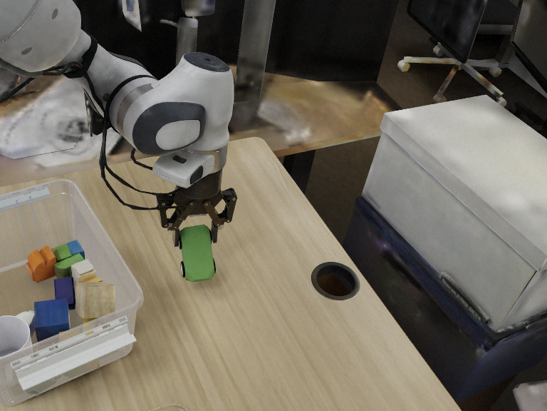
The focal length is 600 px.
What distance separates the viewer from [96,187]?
1251 millimetres

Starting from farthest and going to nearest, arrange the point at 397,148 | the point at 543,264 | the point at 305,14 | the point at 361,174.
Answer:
the point at 361,174 → the point at 305,14 → the point at 397,148 → the point at 543,264

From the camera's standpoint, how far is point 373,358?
41.24 inches

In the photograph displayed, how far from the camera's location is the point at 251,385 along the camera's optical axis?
974mm

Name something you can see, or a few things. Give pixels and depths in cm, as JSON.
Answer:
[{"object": "white cardboard storage box", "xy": [432, 207], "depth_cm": 130.5}, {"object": "green toy car", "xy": [191, 242], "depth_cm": 106.0}, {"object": "white storage box lid", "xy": [456, 148], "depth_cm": 128.6}, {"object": "white brick", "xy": [88, 272], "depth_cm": 103.6}, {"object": "wooden toy block", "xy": [91, 295], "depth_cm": 95.6}]

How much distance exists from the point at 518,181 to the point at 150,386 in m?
0.82

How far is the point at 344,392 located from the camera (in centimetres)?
99.0

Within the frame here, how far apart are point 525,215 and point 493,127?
29.3 cm

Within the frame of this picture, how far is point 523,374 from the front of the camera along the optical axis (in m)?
2.07

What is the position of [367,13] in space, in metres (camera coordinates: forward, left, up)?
(1.717, -0.267, 0.548)

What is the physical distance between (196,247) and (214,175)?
0.524 feet

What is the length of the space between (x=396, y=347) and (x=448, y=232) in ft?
1.07

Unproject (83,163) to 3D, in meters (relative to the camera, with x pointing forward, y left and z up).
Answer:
(1.427, 0.450, 0.099)

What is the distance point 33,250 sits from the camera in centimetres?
104.1

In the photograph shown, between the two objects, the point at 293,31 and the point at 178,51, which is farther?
the point at 293,31

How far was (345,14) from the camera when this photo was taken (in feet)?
5.58

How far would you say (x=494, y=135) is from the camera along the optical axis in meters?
1.35

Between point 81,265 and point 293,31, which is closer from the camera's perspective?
point 81,265
